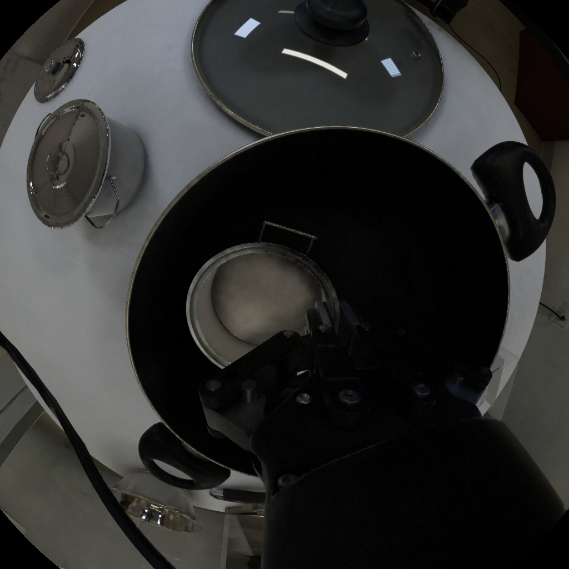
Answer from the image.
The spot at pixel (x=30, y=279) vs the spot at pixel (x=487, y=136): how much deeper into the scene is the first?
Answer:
Roughly 30 millimetres.
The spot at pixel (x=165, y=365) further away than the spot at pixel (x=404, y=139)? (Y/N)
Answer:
Y
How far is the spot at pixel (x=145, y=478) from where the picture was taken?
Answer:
Roughly 293 millimetres from the viewpoint.
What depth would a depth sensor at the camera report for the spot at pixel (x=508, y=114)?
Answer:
163 millimetres or so.
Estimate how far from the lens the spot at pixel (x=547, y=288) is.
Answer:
It's 725 millimetres away.
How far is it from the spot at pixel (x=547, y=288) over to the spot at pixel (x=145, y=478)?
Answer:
It's about 1604 millimetres.
